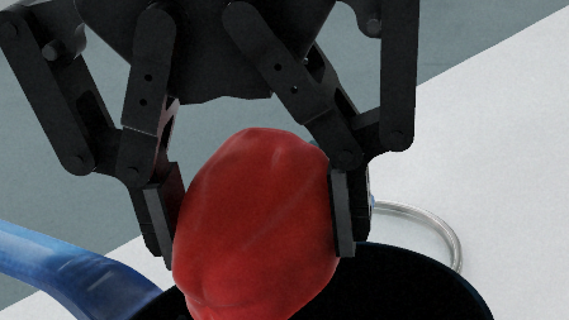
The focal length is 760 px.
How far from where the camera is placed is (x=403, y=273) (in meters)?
0.38

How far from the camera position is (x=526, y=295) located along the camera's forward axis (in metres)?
0.46

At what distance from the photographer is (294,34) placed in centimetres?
25.0

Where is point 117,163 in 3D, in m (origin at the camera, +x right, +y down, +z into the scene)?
(-0.057, 0.002, 0.279)

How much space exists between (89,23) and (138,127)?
36 mm

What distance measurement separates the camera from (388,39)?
0.802ft

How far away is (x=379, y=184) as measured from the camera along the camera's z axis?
627mm

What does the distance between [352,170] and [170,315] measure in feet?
0.50

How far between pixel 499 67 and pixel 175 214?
24.50 inches

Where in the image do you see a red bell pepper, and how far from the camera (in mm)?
(233, 210), 275 mm

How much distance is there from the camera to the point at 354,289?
1.319 ft

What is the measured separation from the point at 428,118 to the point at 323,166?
1.544ft

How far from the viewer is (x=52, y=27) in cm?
26.9

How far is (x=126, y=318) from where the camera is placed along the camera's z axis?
0.38 meters

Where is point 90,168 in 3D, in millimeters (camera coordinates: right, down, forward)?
(-66, 4, 282)

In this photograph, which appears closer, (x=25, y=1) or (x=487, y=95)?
(x=25, y=1)
